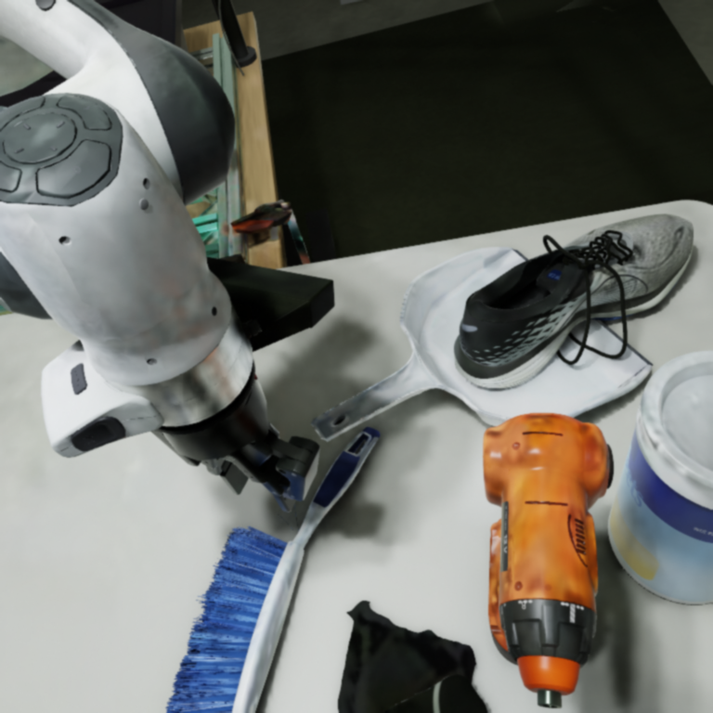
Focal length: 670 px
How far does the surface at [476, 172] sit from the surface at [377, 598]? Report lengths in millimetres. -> 1836 mm
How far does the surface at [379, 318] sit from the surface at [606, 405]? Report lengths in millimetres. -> 274 mm
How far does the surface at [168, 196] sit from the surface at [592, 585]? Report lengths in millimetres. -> 296 mm
